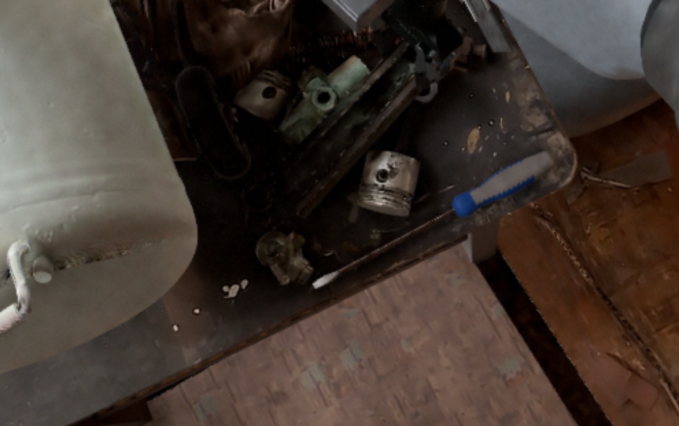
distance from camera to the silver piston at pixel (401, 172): 95.7 centimeters.
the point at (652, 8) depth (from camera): 47.6 centimeters.
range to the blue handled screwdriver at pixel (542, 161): 96.6 centimeters.
